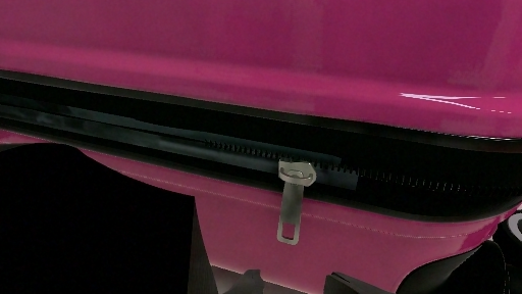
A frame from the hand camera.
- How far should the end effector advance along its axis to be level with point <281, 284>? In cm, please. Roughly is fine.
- 5 cm
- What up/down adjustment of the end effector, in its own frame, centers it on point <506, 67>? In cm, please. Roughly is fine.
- Up: 7 cm
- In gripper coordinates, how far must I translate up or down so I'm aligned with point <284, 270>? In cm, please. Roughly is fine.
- Down: 5 cm
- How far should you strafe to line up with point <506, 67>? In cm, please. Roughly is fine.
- Right: 6 cm
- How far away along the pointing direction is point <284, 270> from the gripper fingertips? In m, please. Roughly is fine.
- 0.04 m
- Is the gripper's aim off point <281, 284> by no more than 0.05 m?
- No
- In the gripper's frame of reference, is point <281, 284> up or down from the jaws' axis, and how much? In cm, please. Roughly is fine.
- Down: 7 cm
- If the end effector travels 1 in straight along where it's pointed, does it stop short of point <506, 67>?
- No
